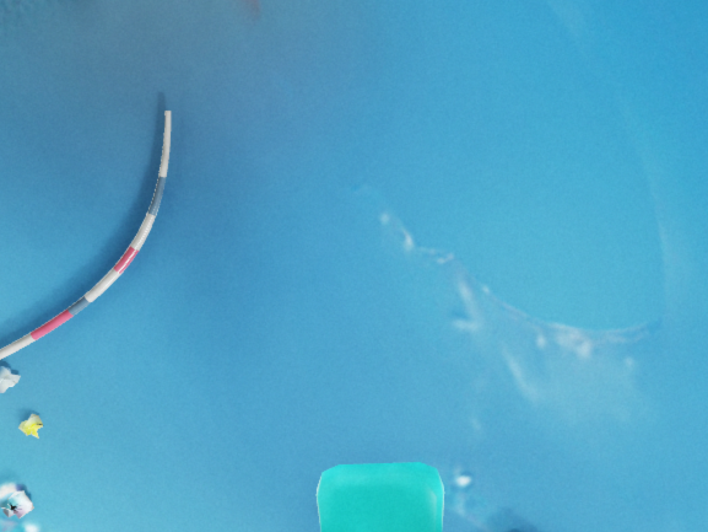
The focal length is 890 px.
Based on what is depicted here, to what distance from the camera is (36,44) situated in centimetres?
15.6

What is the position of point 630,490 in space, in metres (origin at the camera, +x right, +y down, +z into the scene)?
(0.053, 0.043, 0.168)

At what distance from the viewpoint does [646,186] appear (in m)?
0.158

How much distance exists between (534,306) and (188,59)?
0.250 ft

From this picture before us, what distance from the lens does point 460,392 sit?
166mm

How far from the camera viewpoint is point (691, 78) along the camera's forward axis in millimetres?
155

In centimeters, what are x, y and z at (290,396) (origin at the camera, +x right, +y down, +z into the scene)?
(-1.2, 2.4, 16.6)

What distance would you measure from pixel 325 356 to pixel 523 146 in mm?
52

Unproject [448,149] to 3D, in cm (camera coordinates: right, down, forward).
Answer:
(1.7, -2.1, 15.8)

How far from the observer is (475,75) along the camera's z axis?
6.13 inches

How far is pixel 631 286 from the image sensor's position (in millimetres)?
162

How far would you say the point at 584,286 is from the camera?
6.37 inches

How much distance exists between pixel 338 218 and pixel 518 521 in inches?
2.67

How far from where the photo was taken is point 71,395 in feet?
0.548

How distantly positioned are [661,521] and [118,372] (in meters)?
0.107

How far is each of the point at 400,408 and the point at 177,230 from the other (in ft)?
0.174

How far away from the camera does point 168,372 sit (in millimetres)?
166

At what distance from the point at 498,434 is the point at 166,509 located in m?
0.065
